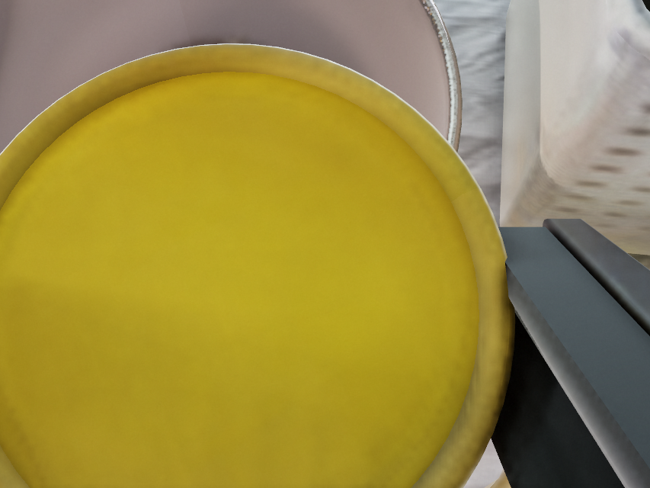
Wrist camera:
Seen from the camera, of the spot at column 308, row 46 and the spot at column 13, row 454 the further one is the spot at column 308, row 46.
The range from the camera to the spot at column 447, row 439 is 71mm.
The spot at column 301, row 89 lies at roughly 81mm from the camera.
